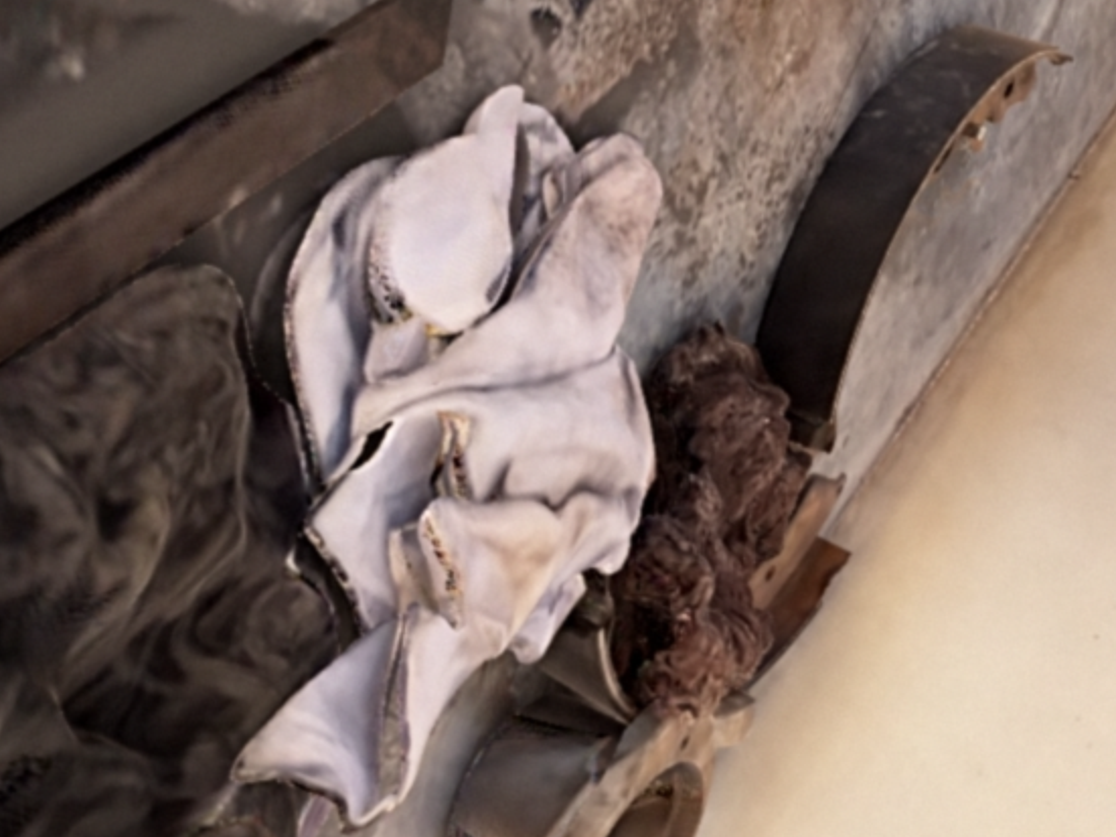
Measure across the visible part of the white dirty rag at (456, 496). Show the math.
True size: about 15.3 cm
Endpoints: (430, 731), (504, 87)
Apparent size = sqrt((504 - 430)^2 + (731 - 87)^2) = 648 px
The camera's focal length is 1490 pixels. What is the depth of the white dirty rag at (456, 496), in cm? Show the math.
Depth = focal length * true size / apparent size = 1490 * 15.3 / 648 = 35.2 cm
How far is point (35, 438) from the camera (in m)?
0.274
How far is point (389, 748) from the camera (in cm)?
44.4
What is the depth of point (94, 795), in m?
0.306
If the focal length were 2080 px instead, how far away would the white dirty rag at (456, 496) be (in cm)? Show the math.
Depth = focal length * true size / apparent size = 2080 * 15.3 / 648 = 49.1 cm
